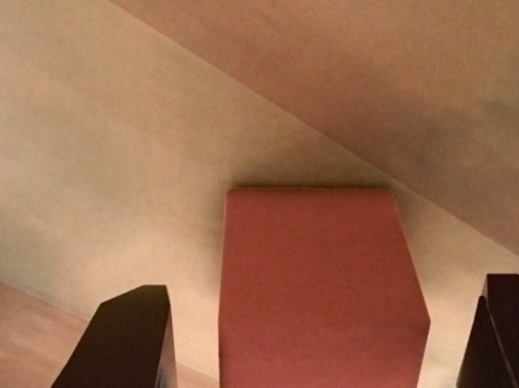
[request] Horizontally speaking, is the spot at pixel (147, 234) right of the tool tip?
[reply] No
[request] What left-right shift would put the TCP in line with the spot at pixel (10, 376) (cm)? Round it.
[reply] 6 to the left
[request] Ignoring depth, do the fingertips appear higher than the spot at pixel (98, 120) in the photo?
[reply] No
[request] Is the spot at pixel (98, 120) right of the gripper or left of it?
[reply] left
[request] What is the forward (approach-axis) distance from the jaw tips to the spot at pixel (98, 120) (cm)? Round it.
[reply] 2
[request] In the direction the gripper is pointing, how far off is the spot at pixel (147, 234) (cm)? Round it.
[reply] 2
